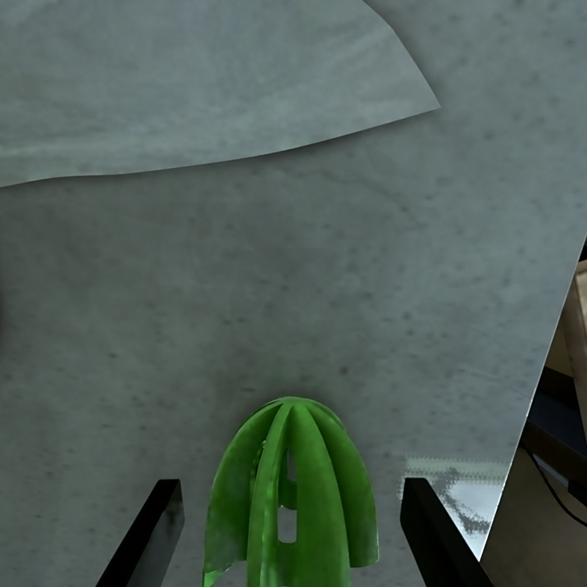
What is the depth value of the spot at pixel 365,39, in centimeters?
The depth of the spot at pixel 365,39 is 7.0 centimeters.
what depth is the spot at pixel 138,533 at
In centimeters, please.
The spot at pixel 138,533 appears at a camera distance of 5.6 centimeters.
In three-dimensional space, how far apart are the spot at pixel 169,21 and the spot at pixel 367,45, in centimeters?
The actual distance between the spot at pixel 169,21 and the spot at pixel 367,45 is close to 7.1 centimeters.
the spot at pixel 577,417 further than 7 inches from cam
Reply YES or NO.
YES
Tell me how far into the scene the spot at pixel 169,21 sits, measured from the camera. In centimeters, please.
The spot at pixel 169,21 has a depth from the camera of 8.0 centimeters.
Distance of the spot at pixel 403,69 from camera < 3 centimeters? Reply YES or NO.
NO
